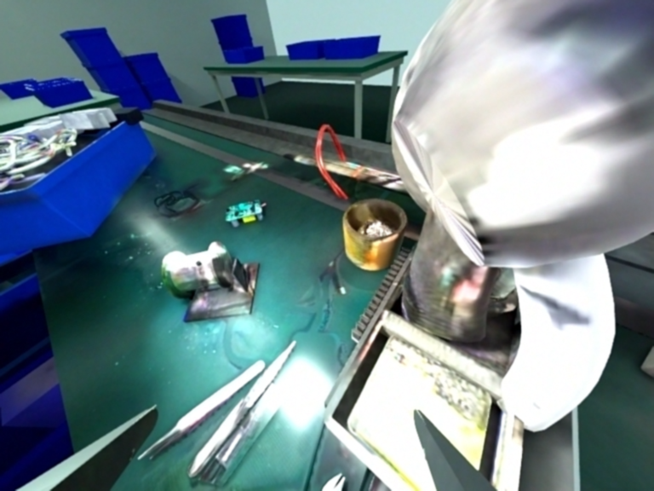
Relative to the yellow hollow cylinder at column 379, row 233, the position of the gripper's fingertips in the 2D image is lower.
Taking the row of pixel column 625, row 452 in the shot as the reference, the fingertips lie above it.
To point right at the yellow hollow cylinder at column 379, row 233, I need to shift 8 cm right and 6 cm up.
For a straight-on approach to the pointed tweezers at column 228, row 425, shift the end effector 7 cm left and 11 cm down.
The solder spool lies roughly 20 cm from the fingertips.
